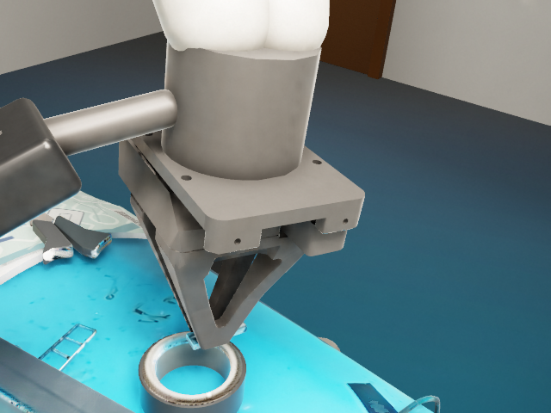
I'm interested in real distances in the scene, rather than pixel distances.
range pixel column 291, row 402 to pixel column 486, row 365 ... 1220 millimeters
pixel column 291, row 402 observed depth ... 305 millimeters
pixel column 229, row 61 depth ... 196 millimeters
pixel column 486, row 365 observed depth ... 1390 millimeters
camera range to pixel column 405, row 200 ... 2004 millimeters
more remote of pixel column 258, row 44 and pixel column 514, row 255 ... pixel column 514, row 255
